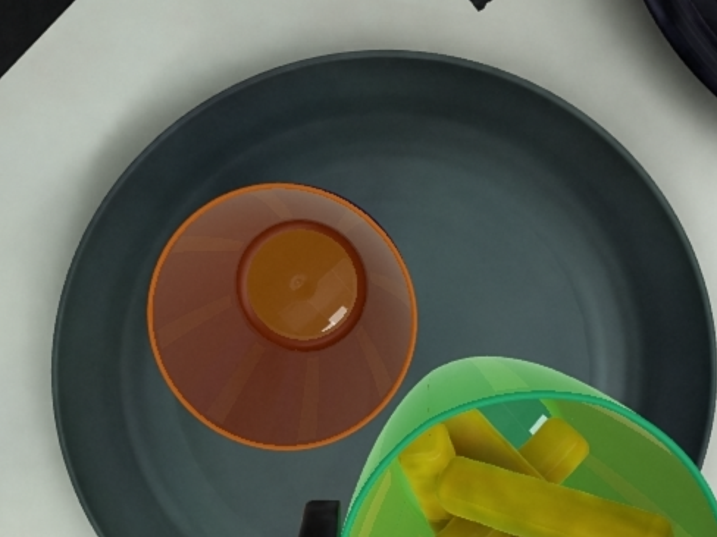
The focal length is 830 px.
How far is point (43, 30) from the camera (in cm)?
105.9
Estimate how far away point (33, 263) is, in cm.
34.2
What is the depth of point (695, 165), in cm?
32.7
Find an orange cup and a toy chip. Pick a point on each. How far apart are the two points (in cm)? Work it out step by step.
Orange cup: pixel (334, 320), depth: about 31.7 cm
Toy chip: pixel (591, 536), depth: about 16.4 cm
Difference in the image plane: about 7.3 cm
Depth difference = 31.7 - 16.4 = 15.3 cm
Distance = sqrt(difference in the image plane^2 + depth difference^2) = sqrt(7.3^2 + 15.3^2) = 17.0 cm
